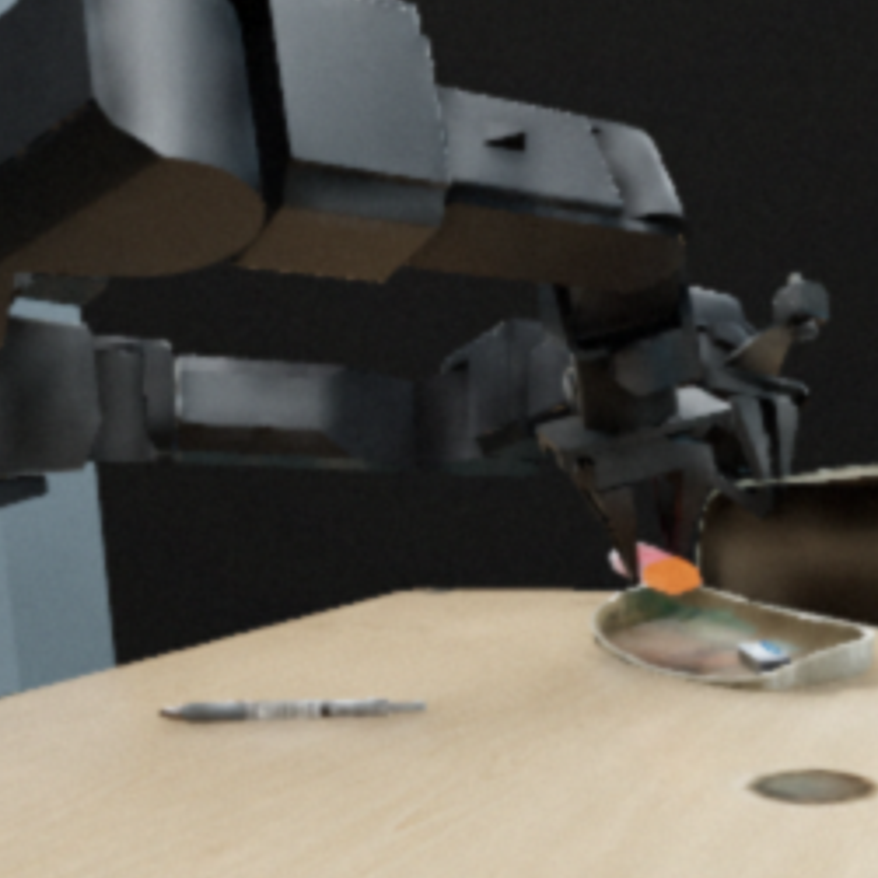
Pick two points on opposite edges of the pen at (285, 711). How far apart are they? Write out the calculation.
Real span ≈ 14.2 cm
Endpoints: (157, 711), (419, 711)
Span in pixels = 419 - 157 = 262 px
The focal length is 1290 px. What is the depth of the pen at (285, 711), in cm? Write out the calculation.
Depth = focal length * real span / span in pixels = 1290 * 14.2 / 262 = 69.9 cm
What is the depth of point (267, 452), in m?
1.138
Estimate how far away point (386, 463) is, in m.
1.190
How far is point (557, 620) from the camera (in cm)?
98.2
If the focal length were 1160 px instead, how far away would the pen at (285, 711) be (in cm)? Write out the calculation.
Depth = focal length * real span / span in pixels = 1160 * 14.2 / 262 = 62.9 cm
